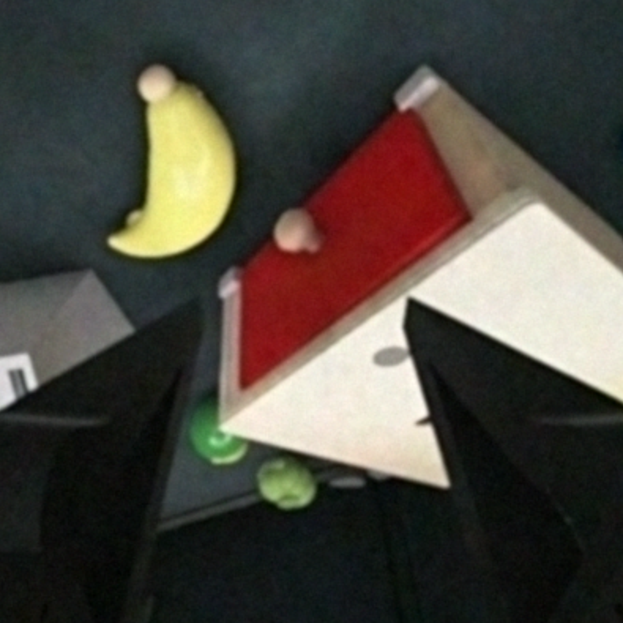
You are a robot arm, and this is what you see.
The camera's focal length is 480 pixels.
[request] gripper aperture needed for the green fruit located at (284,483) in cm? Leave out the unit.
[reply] 5.1
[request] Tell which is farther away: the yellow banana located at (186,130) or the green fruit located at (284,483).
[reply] green fruit
